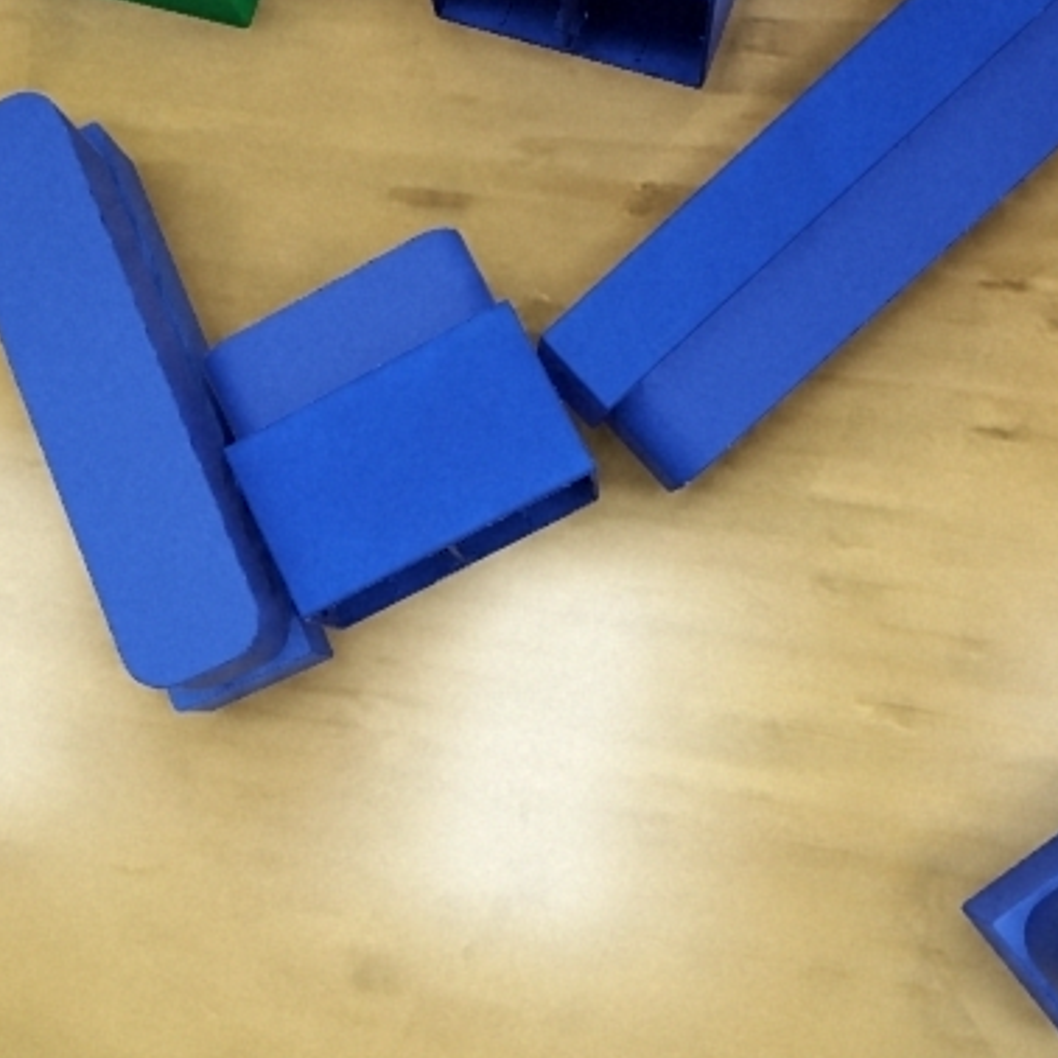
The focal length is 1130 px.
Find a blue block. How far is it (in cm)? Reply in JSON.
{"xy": [102, 384], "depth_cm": 21.6}
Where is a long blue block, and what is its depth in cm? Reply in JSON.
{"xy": [975, 124], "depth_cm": 21.0}
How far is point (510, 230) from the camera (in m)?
0.250
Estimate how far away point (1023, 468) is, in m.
0.230
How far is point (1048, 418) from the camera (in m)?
0.231
